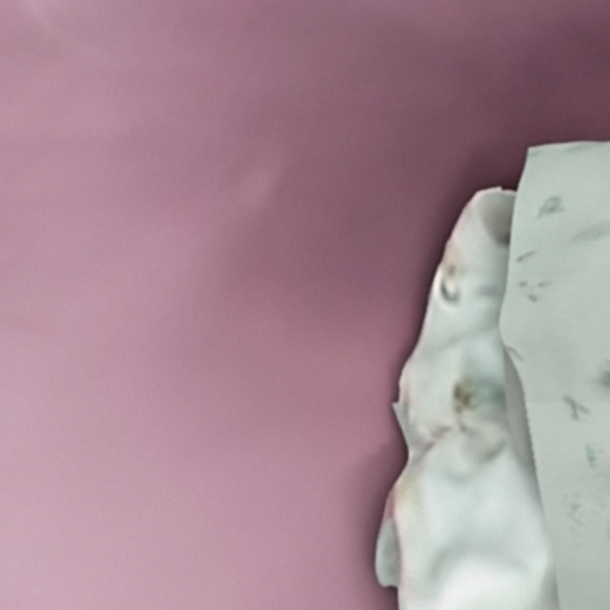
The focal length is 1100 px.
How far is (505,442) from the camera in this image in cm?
48.2

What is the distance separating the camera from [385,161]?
581 mm

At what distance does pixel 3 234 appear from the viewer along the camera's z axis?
592 millimetres

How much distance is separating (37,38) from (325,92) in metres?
0.183

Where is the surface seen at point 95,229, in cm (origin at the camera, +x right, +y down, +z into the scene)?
(-11.3, -4.1, 58.6)

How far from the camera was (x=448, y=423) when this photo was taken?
0.505 m

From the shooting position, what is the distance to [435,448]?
49.3 cm

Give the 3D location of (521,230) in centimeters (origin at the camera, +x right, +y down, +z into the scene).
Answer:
(9.7, -3.4, 51.4)

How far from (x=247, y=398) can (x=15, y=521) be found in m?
0.126

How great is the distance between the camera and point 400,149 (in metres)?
0.583

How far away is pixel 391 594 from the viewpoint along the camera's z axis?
1.610 feet

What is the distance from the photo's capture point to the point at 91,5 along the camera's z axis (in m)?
0.652

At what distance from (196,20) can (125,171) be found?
4.20 inches

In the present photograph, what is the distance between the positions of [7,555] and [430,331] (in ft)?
0.742

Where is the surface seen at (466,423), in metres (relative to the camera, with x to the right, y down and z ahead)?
(0.070, 0.052, 0.502)

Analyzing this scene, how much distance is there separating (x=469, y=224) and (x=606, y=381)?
11.0 centimetres

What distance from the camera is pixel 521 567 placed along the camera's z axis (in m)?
0.455
